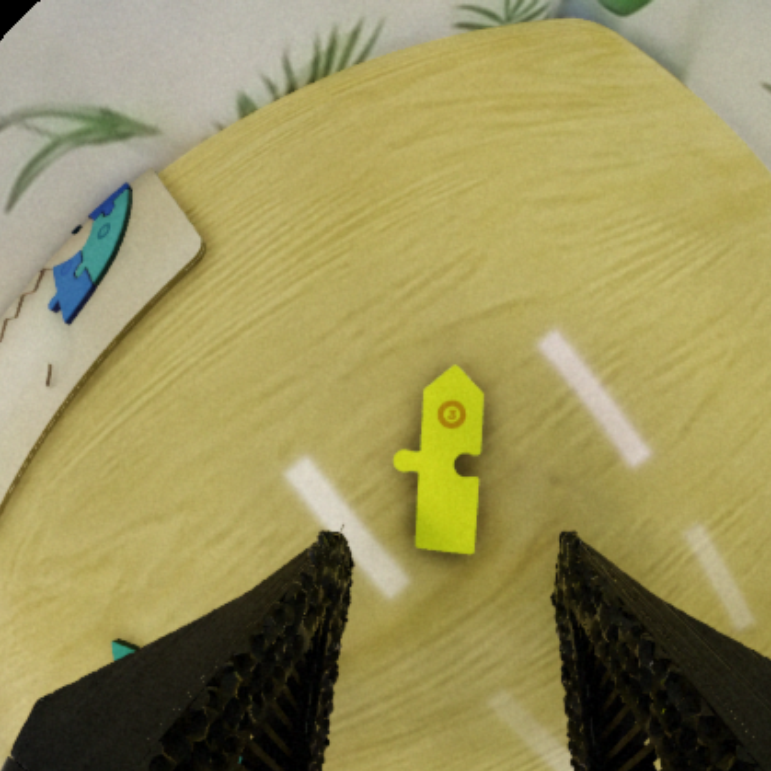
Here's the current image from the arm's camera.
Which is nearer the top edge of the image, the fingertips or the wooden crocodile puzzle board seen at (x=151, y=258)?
The wooden crocodile puzzle board seen at (x=151, y=258).
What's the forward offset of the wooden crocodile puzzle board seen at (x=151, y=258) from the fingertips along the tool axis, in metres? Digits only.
0.101
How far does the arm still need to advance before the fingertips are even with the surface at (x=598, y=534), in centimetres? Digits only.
4.3
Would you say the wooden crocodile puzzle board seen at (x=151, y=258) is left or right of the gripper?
left
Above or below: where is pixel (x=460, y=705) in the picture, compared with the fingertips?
Below.
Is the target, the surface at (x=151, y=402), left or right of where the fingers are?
left
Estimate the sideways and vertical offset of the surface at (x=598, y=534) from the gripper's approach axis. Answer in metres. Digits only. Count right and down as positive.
(+0.057, +0.033)
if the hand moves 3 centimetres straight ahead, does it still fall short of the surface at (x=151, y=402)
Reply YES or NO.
YES.
